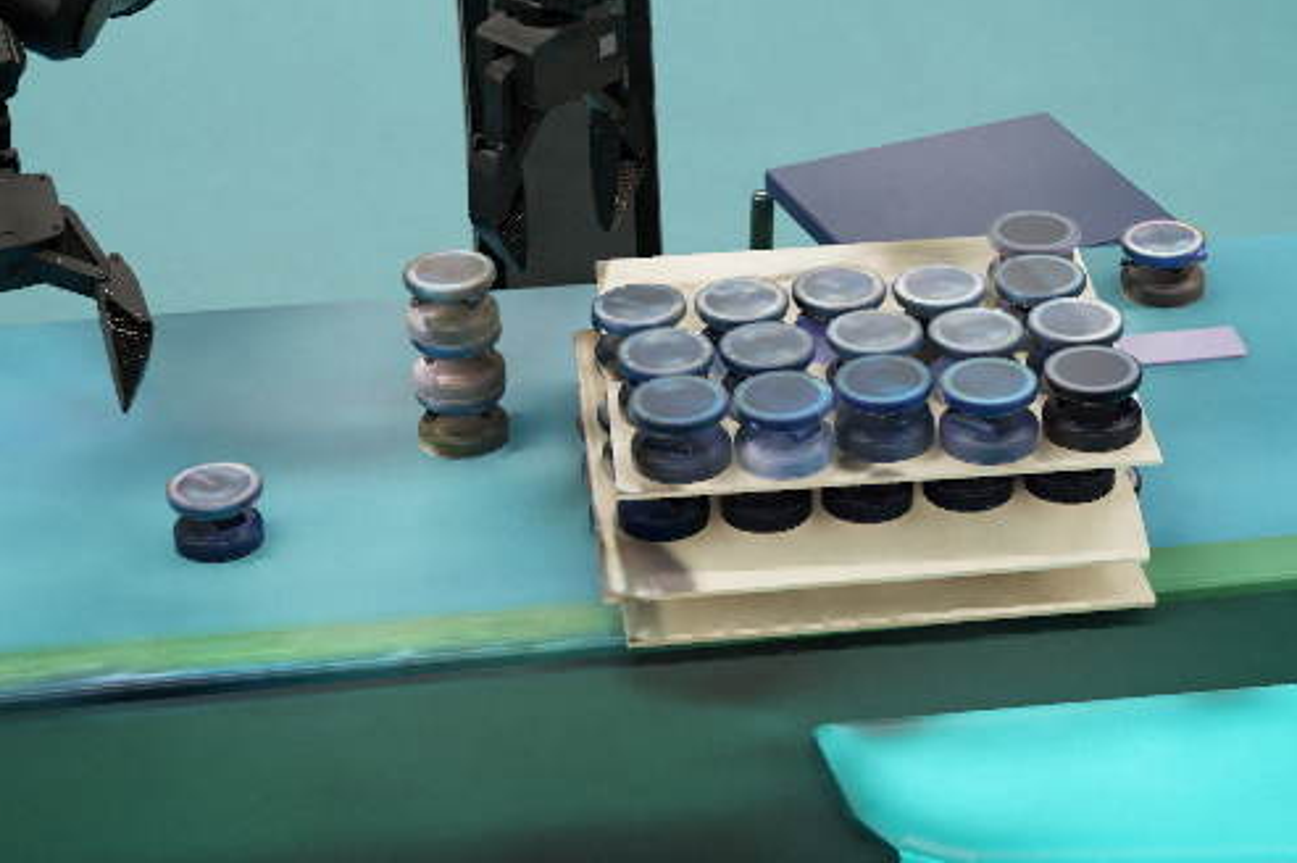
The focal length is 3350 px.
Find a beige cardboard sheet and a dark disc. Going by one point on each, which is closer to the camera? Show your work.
Beige cardboard sheet: at (695, 569), depth ≈ 203.8 cm
Dark disc: at (456, 430), depth ≈ 224.4 cm
Comparison: 203.8 < 224.4
Closer: beige cardboard sheet
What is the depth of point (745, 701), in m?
2.00
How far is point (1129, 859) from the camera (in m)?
1.83
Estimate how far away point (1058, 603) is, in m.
2.06
